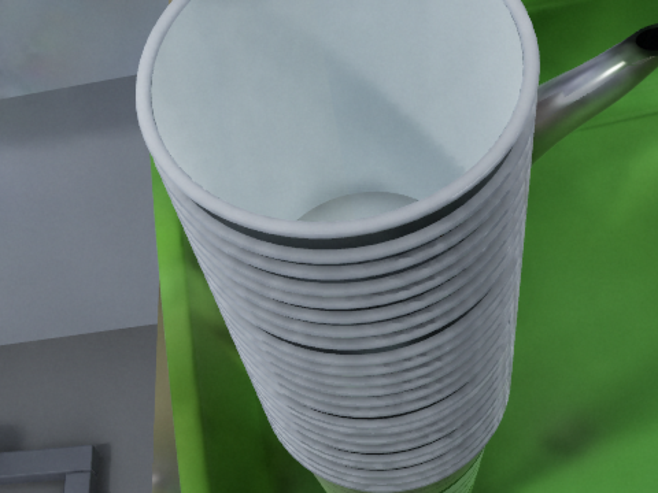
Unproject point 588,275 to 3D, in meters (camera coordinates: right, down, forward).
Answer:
(0.103, 0.012, 0.406)

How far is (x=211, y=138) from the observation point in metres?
0.219

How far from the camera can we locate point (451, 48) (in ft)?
0.703

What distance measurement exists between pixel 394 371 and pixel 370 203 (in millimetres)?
64

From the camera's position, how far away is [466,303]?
204 millimetres

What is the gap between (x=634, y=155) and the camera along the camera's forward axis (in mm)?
433

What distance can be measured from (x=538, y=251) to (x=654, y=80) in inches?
3.97

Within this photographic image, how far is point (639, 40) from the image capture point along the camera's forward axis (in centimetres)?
35.0

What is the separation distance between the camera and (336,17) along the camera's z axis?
0.220 m

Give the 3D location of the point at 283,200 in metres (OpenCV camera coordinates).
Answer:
(-0.011, -0.011, 0.256)

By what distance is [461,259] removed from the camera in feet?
0.620

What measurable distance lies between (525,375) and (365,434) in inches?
6.23

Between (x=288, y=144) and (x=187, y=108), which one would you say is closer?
(x=187, y=108)

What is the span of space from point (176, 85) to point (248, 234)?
41 mm

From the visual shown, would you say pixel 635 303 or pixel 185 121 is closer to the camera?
pixel 185 121

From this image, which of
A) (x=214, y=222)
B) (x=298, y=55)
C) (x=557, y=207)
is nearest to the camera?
(x=214, y=222)

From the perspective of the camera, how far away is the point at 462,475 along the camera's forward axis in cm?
30.7
